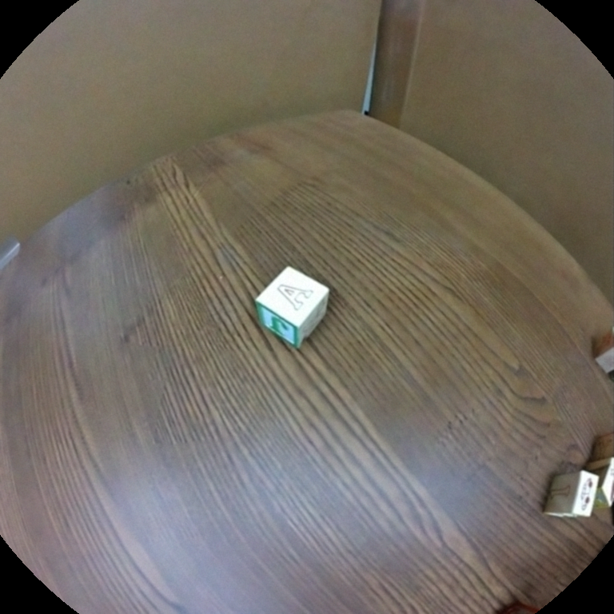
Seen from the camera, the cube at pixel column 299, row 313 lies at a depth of 14cm.
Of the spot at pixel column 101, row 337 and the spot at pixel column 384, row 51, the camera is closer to the spot at pixel column 101, row 337.
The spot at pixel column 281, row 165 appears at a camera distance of 28cm.
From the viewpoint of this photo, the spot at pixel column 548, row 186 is 24cm away.
